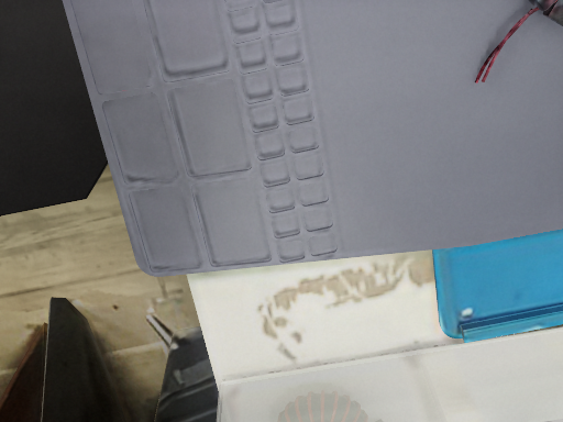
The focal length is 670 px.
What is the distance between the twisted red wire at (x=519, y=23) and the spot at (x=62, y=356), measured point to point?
949 mm
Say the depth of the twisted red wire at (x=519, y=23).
182 mm
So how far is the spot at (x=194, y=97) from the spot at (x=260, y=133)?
22 mm
